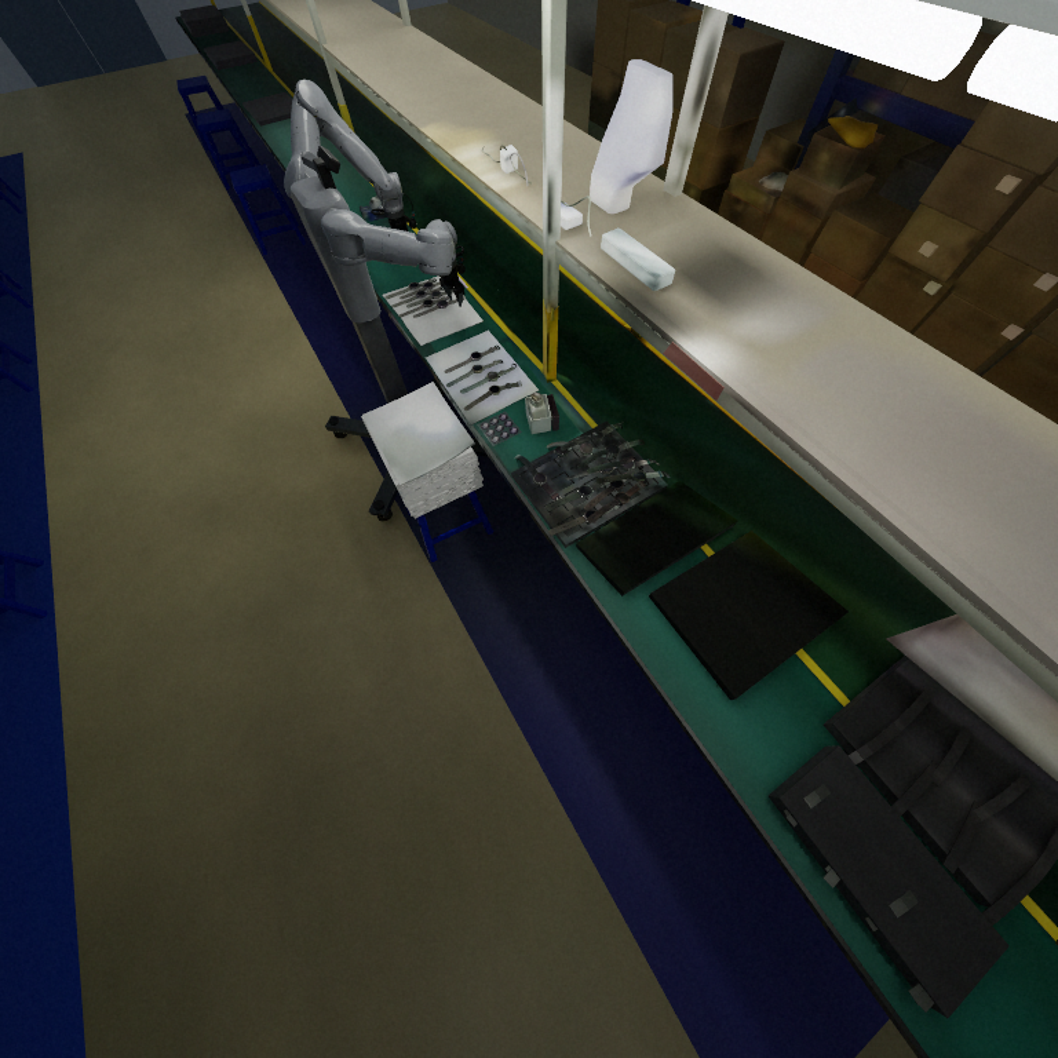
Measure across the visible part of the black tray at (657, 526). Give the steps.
Physical span ≈ 21.9 cm
Edges: (639, 505), (674, 562)
Span in the image = √((674 - 639)² + (562 - 505)²) = 67 px
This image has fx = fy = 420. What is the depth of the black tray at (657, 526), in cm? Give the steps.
Distance from the camera = focal length × physical span / span in the image = 420 × 21.9 / 67 = 137.3 cm
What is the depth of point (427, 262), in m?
1.28
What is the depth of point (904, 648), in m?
1.12
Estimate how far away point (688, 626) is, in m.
1.18
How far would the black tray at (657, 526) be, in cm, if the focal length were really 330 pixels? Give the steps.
Distance from the camera = focal length × physical span / span in the image = 330 × 21.9 / 67 = 107.9 cm
